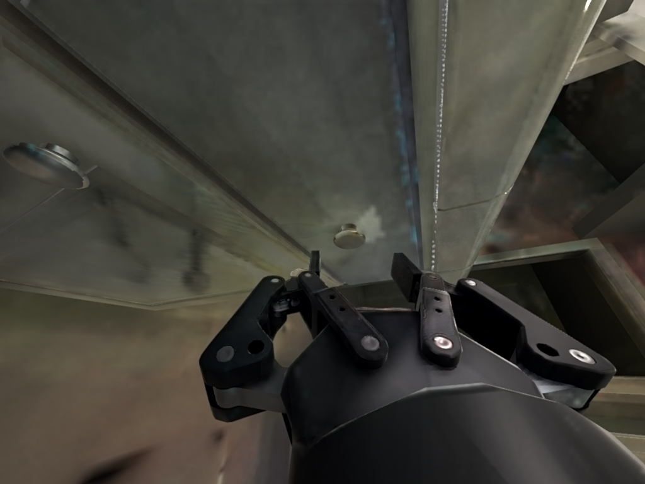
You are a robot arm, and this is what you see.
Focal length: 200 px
What's the camera depth reading for the point at <0, 292> (mm)? Number only.
457
Which one's further back, the point at <39, 105> or the point at <292, 375>?
point at <39, 105>
Camera-to-point at <356, 37> range (mm)? Number only.
84
